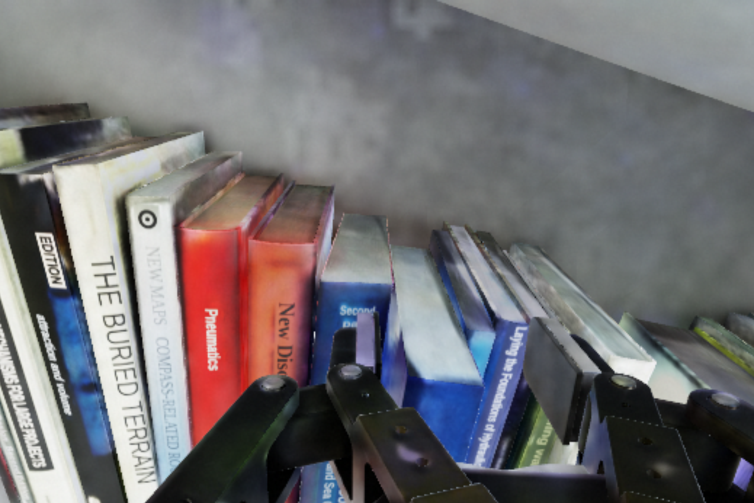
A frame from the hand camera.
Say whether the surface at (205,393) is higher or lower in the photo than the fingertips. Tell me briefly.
In the photo, the surface at (205,393) appears lower than the fingertips.
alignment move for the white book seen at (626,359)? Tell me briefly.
About 8.0 centimetres right and 2.4 centimetres down.
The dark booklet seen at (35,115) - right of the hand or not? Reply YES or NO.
NO
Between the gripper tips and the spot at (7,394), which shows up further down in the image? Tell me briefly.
The spot at (7,394) is further down in the image.
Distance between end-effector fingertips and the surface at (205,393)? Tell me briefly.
About 14.7 centimetres from the surface at (205,393).
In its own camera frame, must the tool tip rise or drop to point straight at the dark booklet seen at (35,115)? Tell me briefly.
In the picture, up.
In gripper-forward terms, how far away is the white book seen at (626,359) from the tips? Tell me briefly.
3.5 centimetres forward.
